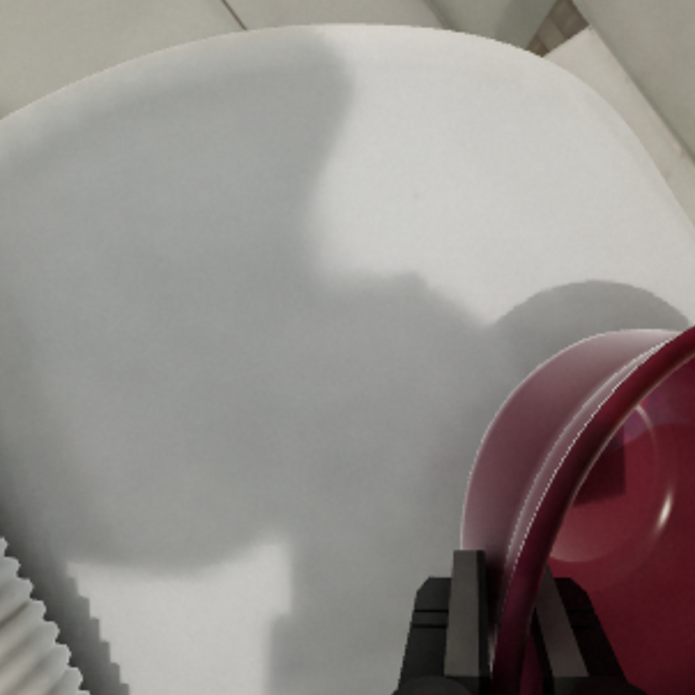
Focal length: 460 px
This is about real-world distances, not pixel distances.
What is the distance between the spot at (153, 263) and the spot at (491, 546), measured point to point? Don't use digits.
One hundred fifty-four millimetres

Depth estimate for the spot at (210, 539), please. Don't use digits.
One hundred ninety-eight millimetres

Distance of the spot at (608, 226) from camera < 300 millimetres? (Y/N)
Y

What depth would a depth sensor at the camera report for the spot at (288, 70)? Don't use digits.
One hundred eighty-three millimetres

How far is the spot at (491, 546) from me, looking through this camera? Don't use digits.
One hundred four millimetres

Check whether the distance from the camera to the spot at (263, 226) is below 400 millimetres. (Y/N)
Y

